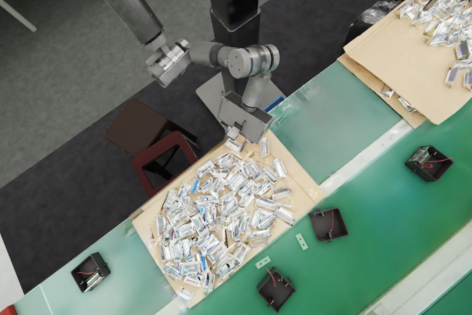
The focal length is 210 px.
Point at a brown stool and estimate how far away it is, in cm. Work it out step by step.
Location: (146, 128)
Opposite edges: (137, 154), (164, 115)
Apparent size = sqrt((164 - 137)**2 + (154 - 115)**2) = 47 px
True size ~ 25.2 cm
Distance = focal length * true size / apparent size = 210 * 25.2 / 47 = 112.6 cm
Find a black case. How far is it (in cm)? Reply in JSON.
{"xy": [438, 172], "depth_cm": 65.2}
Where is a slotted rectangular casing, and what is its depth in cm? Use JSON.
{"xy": [199, 280], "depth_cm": 63.9}
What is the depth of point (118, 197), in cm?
150.7
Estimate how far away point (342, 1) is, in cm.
169.9
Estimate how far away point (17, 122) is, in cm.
173.0
